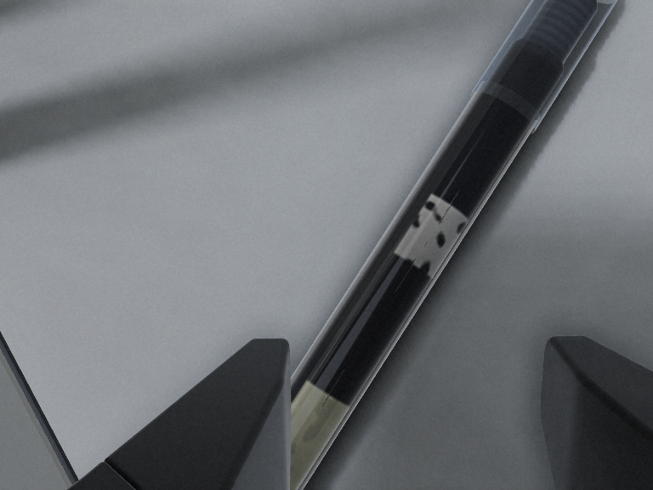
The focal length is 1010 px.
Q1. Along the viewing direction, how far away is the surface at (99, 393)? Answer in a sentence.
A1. Looking through the camera, the surface at (99, 393) is about 14.1 cm away.

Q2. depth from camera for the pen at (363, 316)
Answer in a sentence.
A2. As far as I can tell, the pen at (363, 316) is 13.2 cm from the camera.

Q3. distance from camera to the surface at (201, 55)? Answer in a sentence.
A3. In camera coordinates, the surface at (201, 55) has a depth of 14.5 cm.

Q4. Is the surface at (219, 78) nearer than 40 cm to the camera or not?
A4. Yes

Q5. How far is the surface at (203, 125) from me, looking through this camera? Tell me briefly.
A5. The scene depth at the surface at (203, 125) is 14.4 cm.

